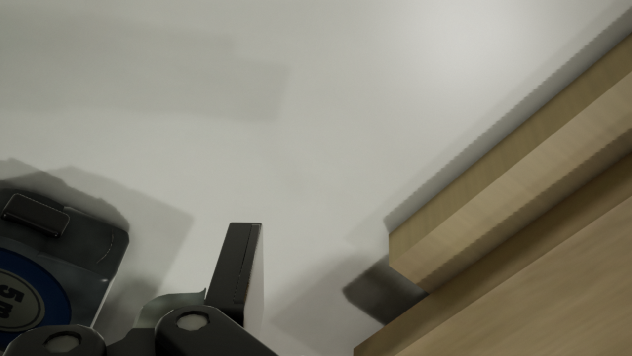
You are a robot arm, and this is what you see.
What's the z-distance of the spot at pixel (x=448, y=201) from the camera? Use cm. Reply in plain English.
Seen from the camera, the spot at pixel (x=448, y=201) lies at a depth of 25.8 cm.
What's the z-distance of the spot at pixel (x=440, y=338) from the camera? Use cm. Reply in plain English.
Seen from the camera, the spot at pixel (x=440, y=338) lies at a depth of 26.0 cm.
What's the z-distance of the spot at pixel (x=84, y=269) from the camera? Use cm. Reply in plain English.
Seen from the camera, the spot at pixel (x=84, y=269) lies at a depth of 26.4 cm.
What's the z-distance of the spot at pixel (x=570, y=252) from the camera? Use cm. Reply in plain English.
Seen from the camera, the spot at pixel (x=570, y=252) lies at a depth of 23.3 cm.
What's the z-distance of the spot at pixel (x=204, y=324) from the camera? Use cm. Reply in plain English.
Seen from the camera, the spot at pixel (x=204, y=324) lies at a depth of 11.1 cm.
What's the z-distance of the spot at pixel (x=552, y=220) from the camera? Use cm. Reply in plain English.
Seen from the camera, the spot at pixel (x=552, y=220) lies at a depth of 24.0 cm.
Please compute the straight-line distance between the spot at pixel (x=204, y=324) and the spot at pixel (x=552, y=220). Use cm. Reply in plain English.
Straight-line distance, the spot at pixel (x=204, y=324) to the spot at pixel (x=552, y=220): 16.1 cm.
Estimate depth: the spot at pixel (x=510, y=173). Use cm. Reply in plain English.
Measured from the camera, the spot at pixel (x=510, y=173) is 23.9 cm away.
